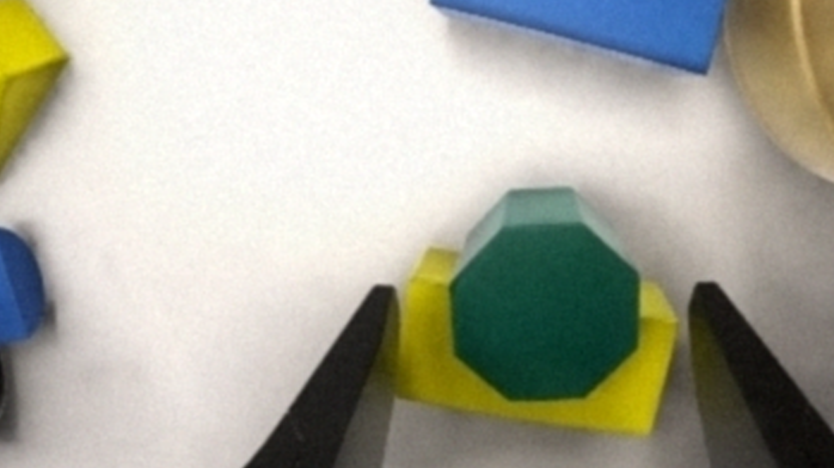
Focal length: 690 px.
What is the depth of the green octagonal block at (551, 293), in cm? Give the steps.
Real size ~ 3.8 cm
Edges: (449, 293), (639, 293)
Apparent size = 639 - 449 = 190 px
Depth = focal length * real size / apparent size = 690 * 3.8 / 190 = 13.8 cm
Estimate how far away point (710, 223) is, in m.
0.173
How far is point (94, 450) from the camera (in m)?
0.184
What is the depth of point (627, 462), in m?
0.182
